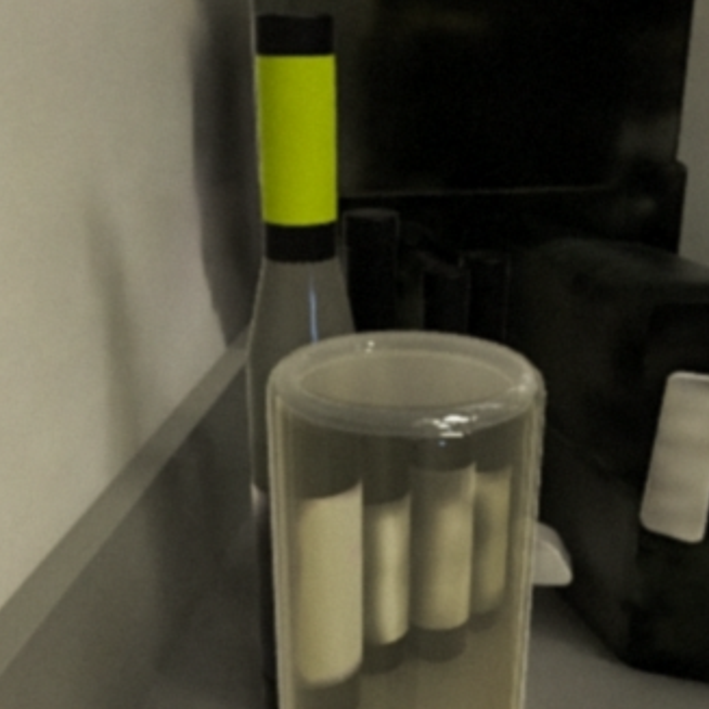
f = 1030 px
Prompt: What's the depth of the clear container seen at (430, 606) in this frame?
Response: 285 mm

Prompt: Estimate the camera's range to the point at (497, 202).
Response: 700 mm

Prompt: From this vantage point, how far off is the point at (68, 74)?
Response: 426 mm

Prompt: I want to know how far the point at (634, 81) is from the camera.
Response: 520 mm

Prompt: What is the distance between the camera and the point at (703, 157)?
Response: 717 mm

